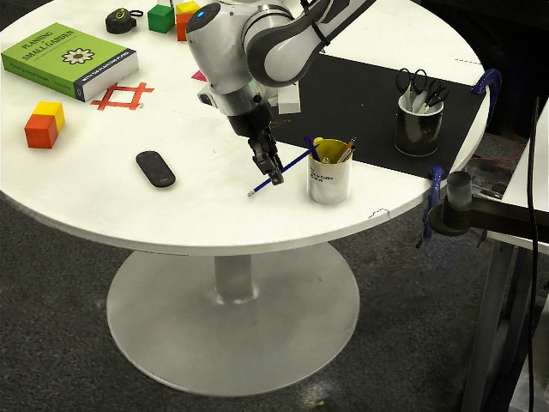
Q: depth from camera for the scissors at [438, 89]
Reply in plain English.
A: The scissors at [438, 89] appears at a camera distance of 173 centimetres.
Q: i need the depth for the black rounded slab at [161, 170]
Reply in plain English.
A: The depth of the black rounded slab at [161, 170] is 172 centimetres.
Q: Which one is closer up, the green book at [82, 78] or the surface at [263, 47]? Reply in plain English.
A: Between the green book at [82, 78] and the surface at [263, 47], the one closer to the camera is the surface at [263, 47].
